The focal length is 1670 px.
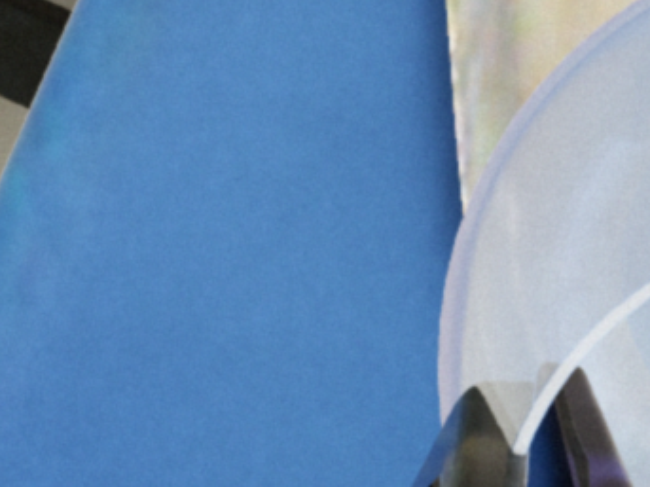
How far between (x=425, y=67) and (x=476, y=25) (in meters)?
0.02

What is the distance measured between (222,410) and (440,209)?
61mm

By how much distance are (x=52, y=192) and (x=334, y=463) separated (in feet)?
0.25

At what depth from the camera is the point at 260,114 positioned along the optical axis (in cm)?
30.3

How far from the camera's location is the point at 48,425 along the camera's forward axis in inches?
13.17

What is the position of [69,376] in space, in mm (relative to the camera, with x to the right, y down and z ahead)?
(-51, 26, 330)

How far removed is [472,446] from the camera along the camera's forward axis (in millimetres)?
152

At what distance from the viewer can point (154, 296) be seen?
320 mm

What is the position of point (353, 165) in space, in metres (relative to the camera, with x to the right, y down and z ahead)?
(0.005, -0.014, 0.302)

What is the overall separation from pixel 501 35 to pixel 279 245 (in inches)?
2.34

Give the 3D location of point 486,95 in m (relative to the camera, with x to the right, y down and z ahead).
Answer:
(0.027, -0.025, 0.284)

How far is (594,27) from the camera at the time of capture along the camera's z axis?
10.82 inches

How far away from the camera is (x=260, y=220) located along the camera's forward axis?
31.0 cm

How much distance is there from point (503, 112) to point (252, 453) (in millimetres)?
87

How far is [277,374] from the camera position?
31.9cm

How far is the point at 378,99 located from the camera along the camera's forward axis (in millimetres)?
297

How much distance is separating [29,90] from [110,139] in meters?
0.88

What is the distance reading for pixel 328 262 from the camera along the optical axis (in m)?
0.31
